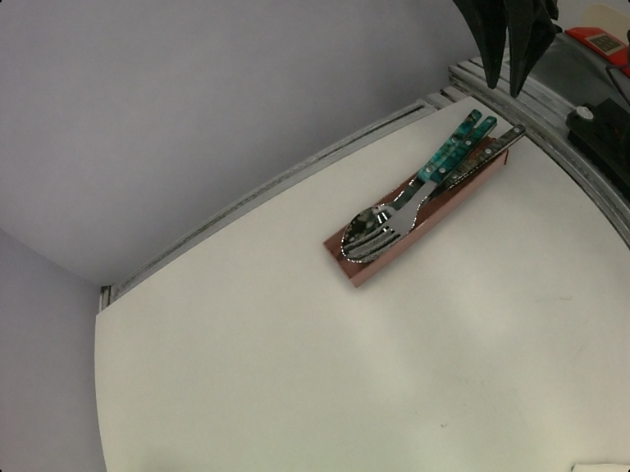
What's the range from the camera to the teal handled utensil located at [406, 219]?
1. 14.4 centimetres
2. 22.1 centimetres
2.
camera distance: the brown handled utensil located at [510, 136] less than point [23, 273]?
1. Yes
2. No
1.
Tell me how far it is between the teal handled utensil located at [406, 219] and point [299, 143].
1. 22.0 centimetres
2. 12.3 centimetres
1.
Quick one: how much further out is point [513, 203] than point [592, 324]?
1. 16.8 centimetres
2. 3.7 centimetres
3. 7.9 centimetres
3.
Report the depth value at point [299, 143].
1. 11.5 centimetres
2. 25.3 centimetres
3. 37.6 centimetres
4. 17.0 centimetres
3.
